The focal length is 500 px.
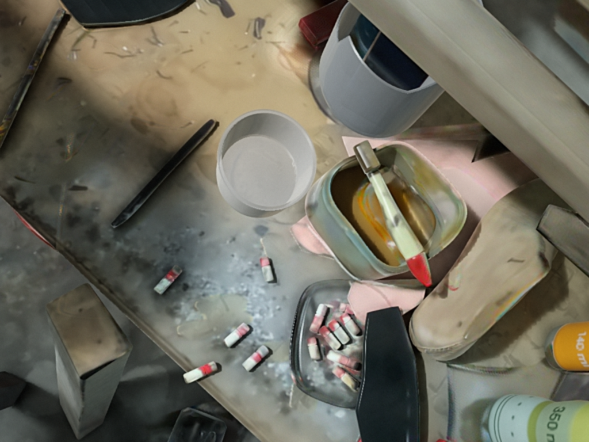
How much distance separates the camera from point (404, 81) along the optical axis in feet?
1.50

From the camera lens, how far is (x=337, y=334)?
1.466 feet

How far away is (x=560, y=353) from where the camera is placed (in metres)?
0.50

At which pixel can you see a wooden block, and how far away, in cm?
[90,380], 43.2 cm

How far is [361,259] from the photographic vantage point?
0.43 m

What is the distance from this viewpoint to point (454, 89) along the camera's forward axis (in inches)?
11.04

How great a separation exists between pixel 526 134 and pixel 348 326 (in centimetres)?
24.1

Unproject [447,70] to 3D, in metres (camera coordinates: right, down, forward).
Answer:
(0.084, -0.083, 0.275)

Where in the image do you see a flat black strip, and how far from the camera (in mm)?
[383,388], 441 mm

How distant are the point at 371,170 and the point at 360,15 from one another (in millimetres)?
170

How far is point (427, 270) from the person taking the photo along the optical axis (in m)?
0.42

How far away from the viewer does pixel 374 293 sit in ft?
1.54

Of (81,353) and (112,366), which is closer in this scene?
(81,353)

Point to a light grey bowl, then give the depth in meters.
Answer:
[267,167], 0.487 meters

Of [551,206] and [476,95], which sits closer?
[476,95]

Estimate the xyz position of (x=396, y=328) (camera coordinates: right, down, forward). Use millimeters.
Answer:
(94, 98, 459)

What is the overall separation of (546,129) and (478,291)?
0.22 meters

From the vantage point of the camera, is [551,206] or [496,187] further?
[496,187]

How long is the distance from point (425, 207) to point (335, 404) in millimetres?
206

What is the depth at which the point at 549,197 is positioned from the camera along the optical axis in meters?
0.53

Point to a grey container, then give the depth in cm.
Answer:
[347, 79], 46.7 cm
